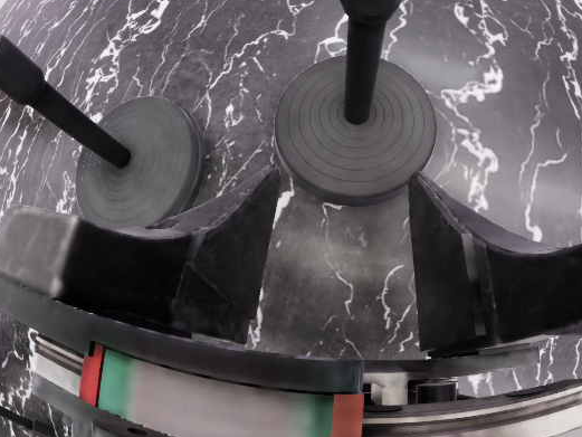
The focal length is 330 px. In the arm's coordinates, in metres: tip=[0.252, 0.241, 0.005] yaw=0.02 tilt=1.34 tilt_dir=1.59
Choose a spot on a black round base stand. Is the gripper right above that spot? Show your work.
Black round base stand: at (369, 151)
Going straight down, the gripper lands at: (343, 196)
Offset right in the picture ≈ 0.015 m
Offset up in the picture ≈ 0.027 m
Picture right, in the arm's axes = (cos(yaw), sin(yaw)) = (cos(0.02), sin(0.02)) = (1.000, 0.020)
Picture up, in the arm's axes = (-sin(yaw), cos(yaw)) = (-0.020, 1.000)
Move = offset right · picture right + offset up · picture up = 0.015 · (1.000, 0.020) + 0.027 · (-0.020, 1.000) = (0.014, 0.027) m
New position = tip + move = (0.252, 0.241) + (0.014, 0.027) = (0.266, 0.268) m
Distance to move = √(0.014² + 0.027²) = 0.030 m
Lined up (within 0.02 m)? 0.030 ≥ 0.02, so no
